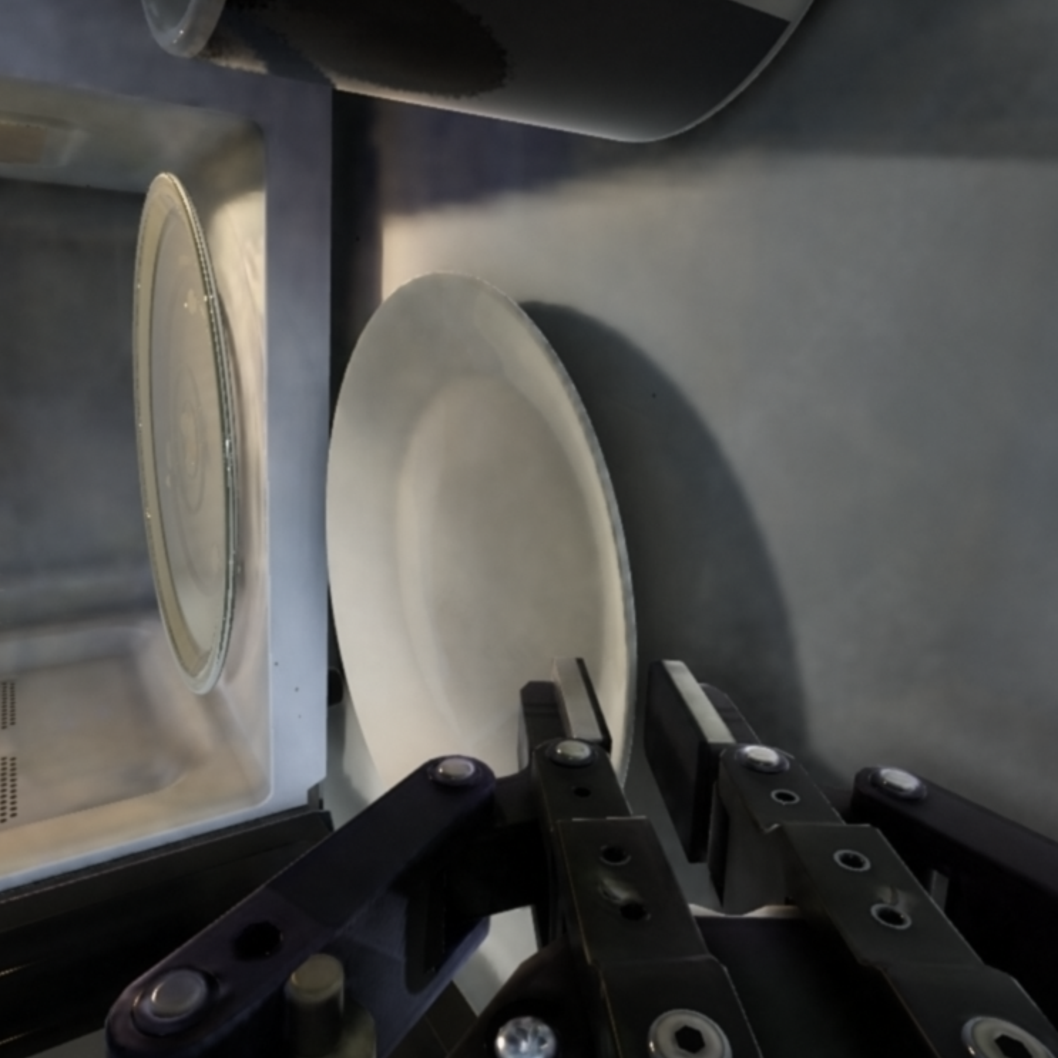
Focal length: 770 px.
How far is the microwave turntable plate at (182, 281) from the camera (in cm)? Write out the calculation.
Real span ≈ 24.7 cm
Edge pixels: (167, 172), (204, 693)
Span in pixels = sqrt((204 - 167)^2 + (693 - 172)^2) = 522 px
Depth = focal length * real span / span in pixels = 770 * 24.7 / 522 = 36.4 cm
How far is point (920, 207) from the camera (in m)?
0.124
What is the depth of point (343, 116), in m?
0.328
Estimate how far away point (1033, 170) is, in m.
0.110
